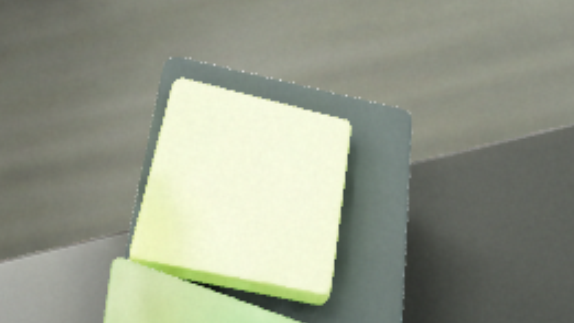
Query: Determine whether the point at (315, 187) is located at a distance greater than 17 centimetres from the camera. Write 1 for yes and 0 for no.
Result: 1
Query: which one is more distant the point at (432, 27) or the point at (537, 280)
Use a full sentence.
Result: Of the point at (432, 27) and the point at (537, 280), the one with the larger depth is the point at (432, 27).
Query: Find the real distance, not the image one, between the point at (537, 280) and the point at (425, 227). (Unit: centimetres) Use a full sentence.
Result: The distance from the point at (537, 280) to the point at (425, 227) is 3 centimetres.
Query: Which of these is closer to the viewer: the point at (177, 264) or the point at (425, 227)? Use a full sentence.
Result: Of the point at (177, 264) and the point at (425, 227), the shallower in depth is the point at (177, 264).
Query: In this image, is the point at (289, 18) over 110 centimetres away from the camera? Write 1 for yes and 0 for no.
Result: 1
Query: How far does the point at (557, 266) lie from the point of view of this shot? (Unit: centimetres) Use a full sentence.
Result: From the lens, the point at (557, 266) is about 38 centimetres away.
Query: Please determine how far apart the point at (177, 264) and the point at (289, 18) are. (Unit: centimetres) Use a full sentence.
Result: The point at (177, 264) and the point at (289, 18) are 111 centimetres apart.
